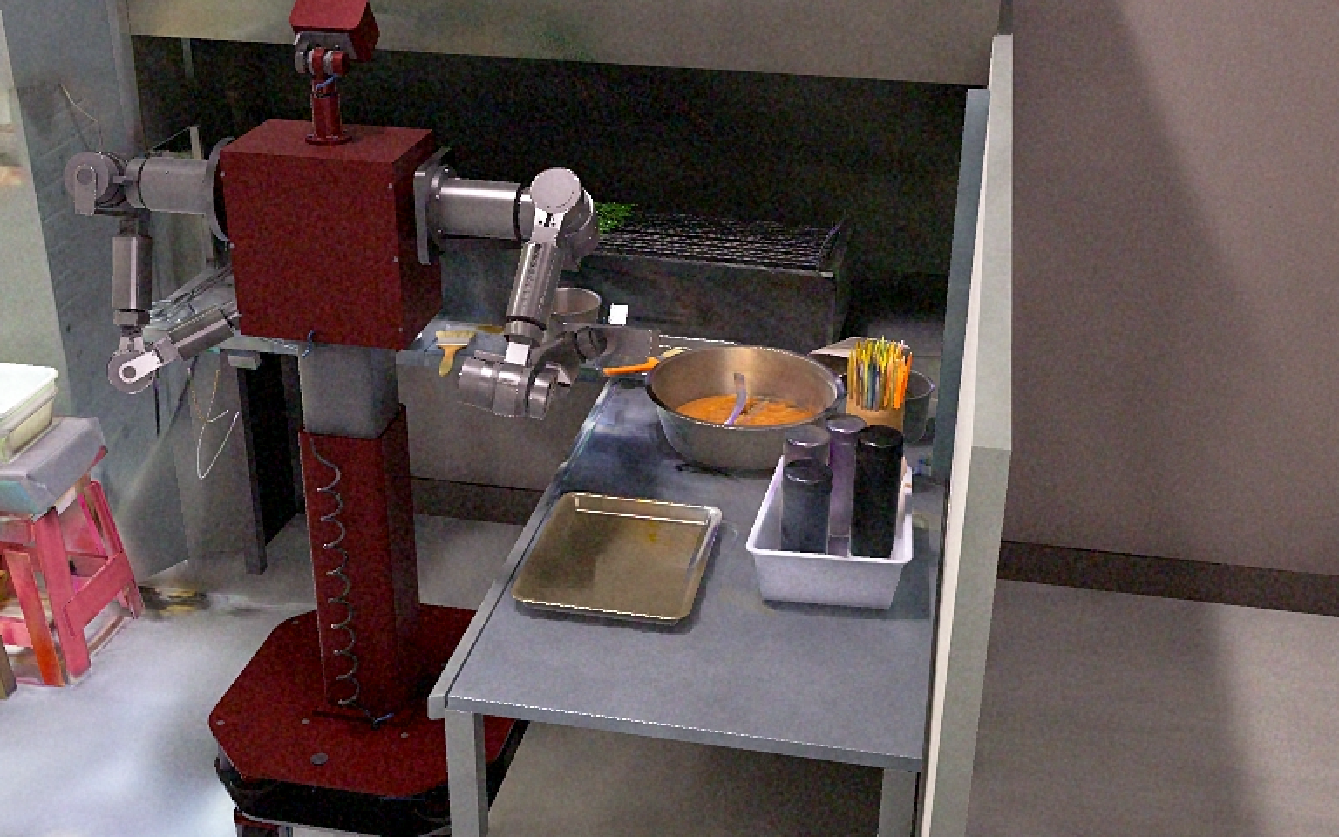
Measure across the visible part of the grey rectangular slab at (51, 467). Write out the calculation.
Actual size ≈ 11.9 cm
Opposite edges: (31, 444), (70, 488)
Size in the image = √((70 - 31)² + (488 - 444)²) = 59 px
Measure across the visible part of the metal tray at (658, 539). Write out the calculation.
Actual size ≈ 25.3 cm
Opposite edges: (533, 546), (704, 566)
Size in the image = √((704 - 533)² + (566 - 546)²) = 172 px
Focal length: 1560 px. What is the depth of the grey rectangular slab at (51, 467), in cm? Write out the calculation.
Distance = focal length × actual size / size in the image = 1560 × 11.9 / 59 = 314.6 cm
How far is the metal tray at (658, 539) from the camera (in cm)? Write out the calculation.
Distance = focal length × actual size / size in the image = 1560 × 25.3 / 172 = 229.5 cm
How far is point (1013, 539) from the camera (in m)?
3.652
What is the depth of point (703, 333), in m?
2.986
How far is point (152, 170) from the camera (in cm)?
233.9
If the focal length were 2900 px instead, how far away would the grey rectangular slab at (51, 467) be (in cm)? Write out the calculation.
Distance = focal length × actual size / size in the image = 2900 × 11.9 / 59 = 584.9 cm
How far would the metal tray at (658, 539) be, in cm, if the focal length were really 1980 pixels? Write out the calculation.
Distance = focal length × actual size / size in the image = 1980 × 25.3 / 172 = 291.2 cm
